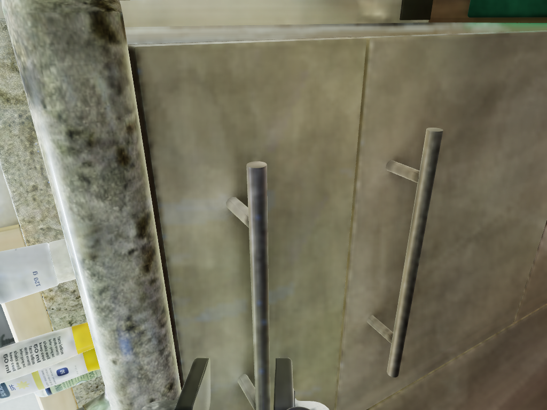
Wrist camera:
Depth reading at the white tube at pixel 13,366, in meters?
0.458 metres
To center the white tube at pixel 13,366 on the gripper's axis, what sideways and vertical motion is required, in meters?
Left: 0.291 metres, then down: 0.146 metres
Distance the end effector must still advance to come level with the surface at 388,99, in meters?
0.101 metres
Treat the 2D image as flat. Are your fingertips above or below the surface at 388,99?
Below
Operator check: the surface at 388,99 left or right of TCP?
Right
